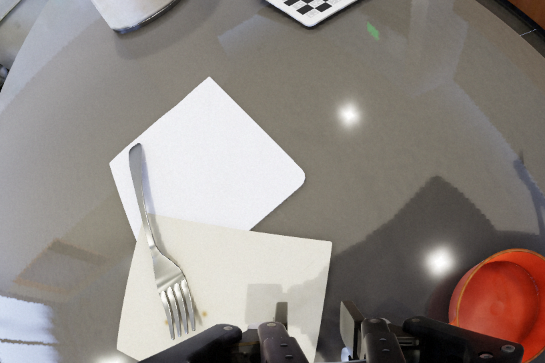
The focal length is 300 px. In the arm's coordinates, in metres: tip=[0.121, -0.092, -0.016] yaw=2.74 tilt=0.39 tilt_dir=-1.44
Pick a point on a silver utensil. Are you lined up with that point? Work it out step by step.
Silver utensil: at (163, 268)
Going straight down, the gripper lands at: (317, 316)
Error right in the image ≈ -0.119 m
Error up in the image ≈ 0.031 m
Image right, in the arm's axes = (cos(yaw), sin(yaw)) = (cos(2.74), sin(2.74)) = (-0.920, 0.391)
Image up, in the arm's axes = (-sin(yaw), cos(yaw)) = (-0.391, -0.920)
Move = error right × image right + error up × image up = -0.119 × (-0.920, 0.391) + 0.031 × (-0.391, -0.920) = (0.097, -0.075) m
Target = tip + move = (0.121, -0.092) + (0.097, -0.075) = (0.218, -0.167) m
Length of the move = √(0.097² + (-0.075)²) = 0.123 m
Lined up (within 0.02 m)? 0.123 ≥ 0.02, so no
